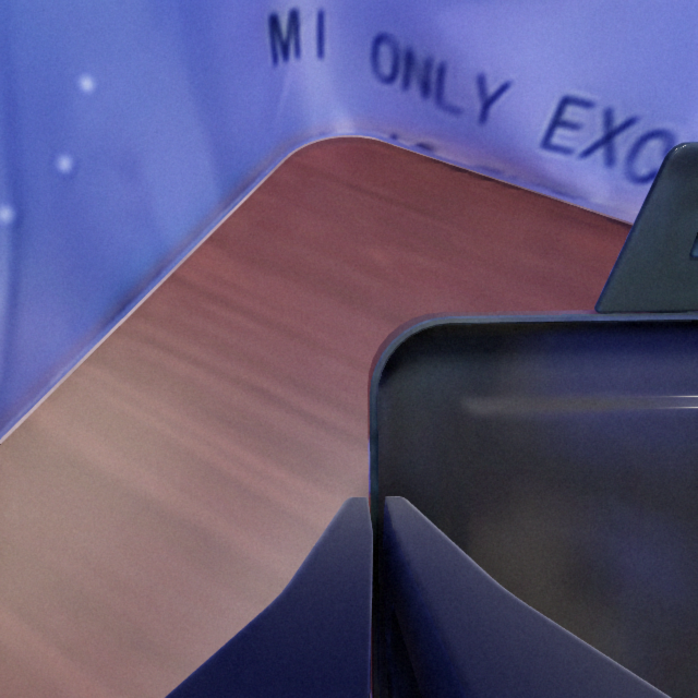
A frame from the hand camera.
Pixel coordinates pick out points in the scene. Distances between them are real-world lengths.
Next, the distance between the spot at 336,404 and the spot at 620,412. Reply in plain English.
It comes to 14.3 cm.
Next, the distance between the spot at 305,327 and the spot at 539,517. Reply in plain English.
It comes to 16.6 cm.
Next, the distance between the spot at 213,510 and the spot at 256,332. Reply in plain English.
It comes to 8.2 cm.
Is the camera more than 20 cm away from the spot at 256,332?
Yep.
